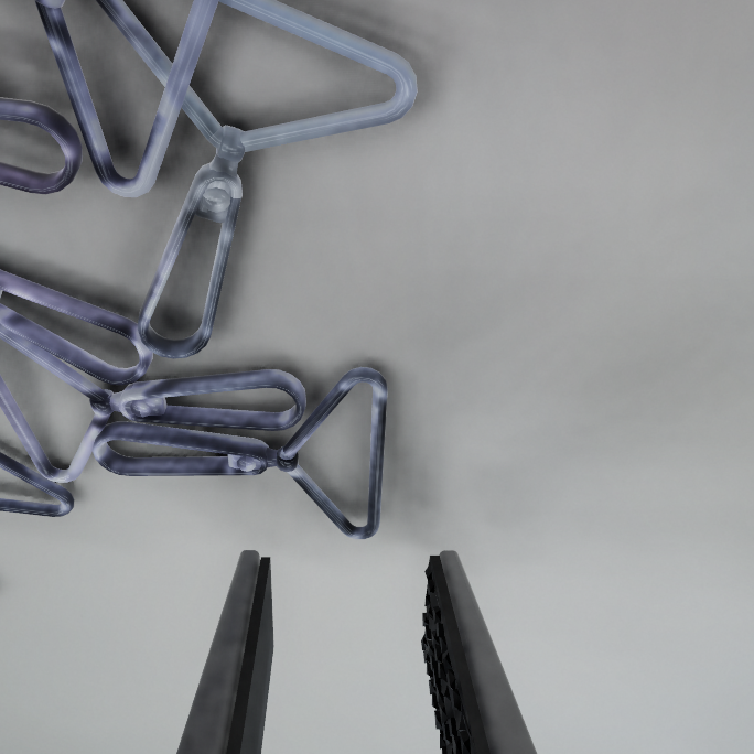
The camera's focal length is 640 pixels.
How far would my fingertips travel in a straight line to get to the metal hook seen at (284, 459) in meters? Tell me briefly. Something like 0.035 m.
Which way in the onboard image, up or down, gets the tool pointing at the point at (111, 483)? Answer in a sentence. The gripper should go up.
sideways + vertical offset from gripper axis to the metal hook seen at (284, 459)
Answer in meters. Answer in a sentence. The gripper should go 0.014 m to the left and 0.031 m up.
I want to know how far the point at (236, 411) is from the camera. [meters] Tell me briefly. Maybe 0.133 m.
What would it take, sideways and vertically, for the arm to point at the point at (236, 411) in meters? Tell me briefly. 0.024 m to the left and 0.042 m up.
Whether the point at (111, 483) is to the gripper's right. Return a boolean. False
